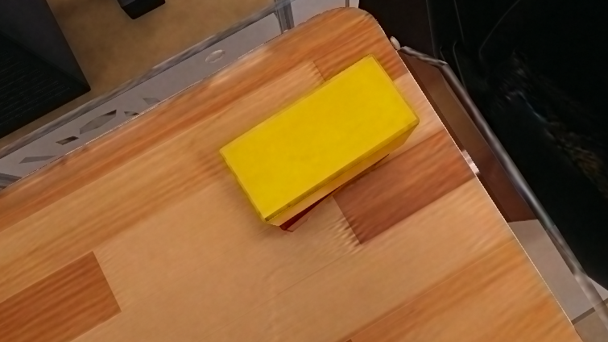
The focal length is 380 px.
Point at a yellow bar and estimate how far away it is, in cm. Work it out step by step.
Location: (279, 150)
Edges: (243, 191), (400, 91)
Span in the image = √((400 − 243)² + (191 − 91)²) = 186 px
Physical span ≈ 6.0 cm
Distance from the camera = focal length × physical span / span in the image = 380 × 6.0 / 186 = 12.3 cm
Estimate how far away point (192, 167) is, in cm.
18.3
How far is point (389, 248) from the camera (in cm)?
17.6
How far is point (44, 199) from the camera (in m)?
0.18
